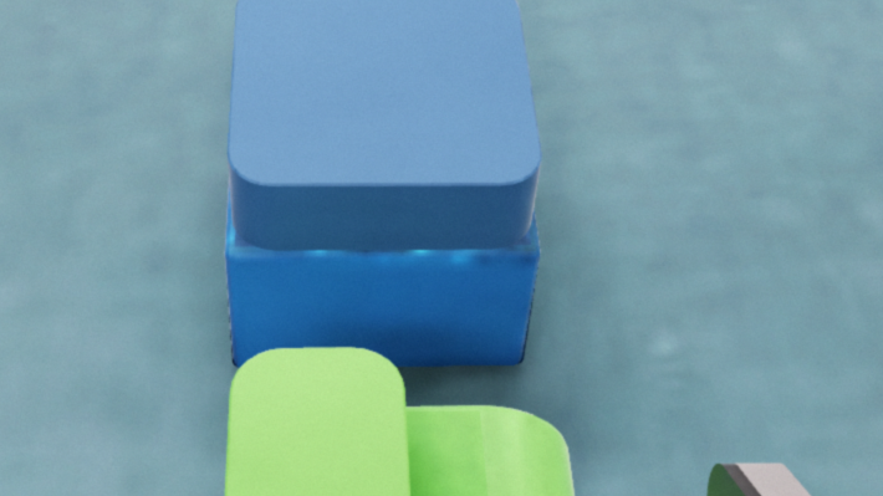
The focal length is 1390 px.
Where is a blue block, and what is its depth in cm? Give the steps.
Location: (327, 80)
Edge pixels: (228, 174), (539, 174)
Span in the image = 539 − 228 = 311 px
True span ≈ 5.9 cm
Depth = focal length × true span / span in the image = 1390 × 5.9 / 311 = 26.4 cm
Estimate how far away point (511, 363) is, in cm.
30.3
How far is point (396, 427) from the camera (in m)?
0.224
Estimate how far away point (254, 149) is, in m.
0.265
